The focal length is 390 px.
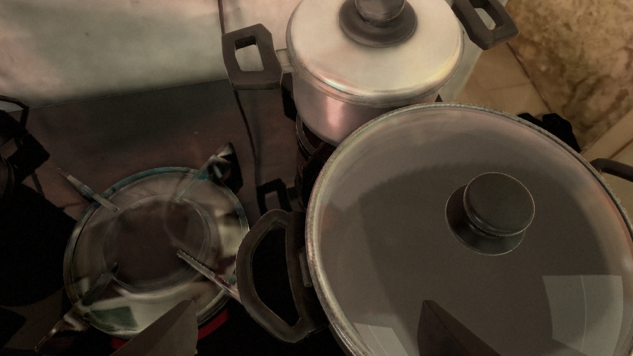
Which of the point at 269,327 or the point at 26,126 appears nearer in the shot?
the point at 269,327

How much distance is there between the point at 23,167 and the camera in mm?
477

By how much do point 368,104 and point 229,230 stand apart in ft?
0.684

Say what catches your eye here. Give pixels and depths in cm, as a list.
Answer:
- black pot (311, 312): 26.0 cm
- burner grate (68, 328): 35.1 cm
- silver pot lid (357, 41): 35.1 cm

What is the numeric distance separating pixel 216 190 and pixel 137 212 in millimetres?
87

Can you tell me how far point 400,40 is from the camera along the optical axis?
0.349 m

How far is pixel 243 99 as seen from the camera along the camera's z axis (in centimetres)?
53.7

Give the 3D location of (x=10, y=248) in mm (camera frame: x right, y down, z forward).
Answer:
(-331, 76, 426)

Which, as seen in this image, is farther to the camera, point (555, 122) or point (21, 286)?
point (555, 122)

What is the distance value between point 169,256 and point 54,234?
0.149 meters

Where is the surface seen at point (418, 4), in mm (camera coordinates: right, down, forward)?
(97, -166, 376)

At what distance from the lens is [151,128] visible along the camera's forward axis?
51.0 centimetres

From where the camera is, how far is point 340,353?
1.250 feet

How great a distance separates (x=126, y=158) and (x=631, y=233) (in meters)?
0.504

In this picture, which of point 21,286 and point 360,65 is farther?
point 21,286

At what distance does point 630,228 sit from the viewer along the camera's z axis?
10.90 inches

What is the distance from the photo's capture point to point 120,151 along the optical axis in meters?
0.491

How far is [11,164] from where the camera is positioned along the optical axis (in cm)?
47.9
